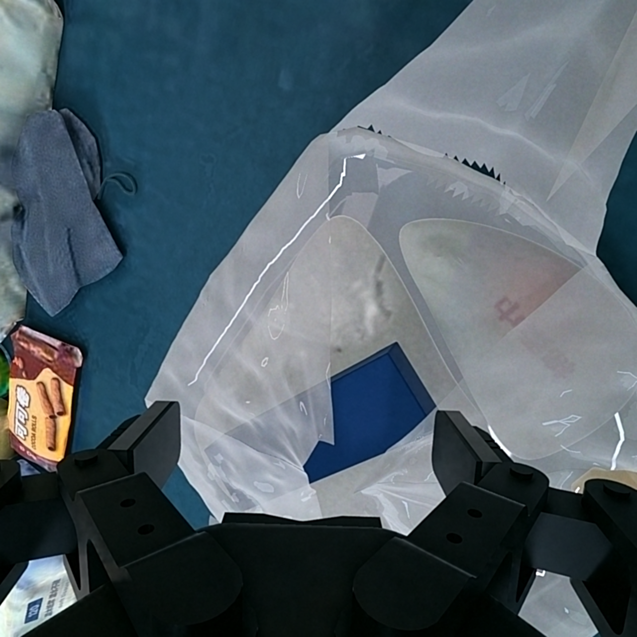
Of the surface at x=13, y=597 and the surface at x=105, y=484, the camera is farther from the surface at x=13, y=597.
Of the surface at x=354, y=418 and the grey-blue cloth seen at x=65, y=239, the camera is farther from the grey-blue cloth seen at x=65, y=239.
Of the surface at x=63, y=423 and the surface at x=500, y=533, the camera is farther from the surface at x=63, y=423.
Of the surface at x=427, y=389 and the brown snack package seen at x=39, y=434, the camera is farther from the brown snack package seen at x=39, y=434.
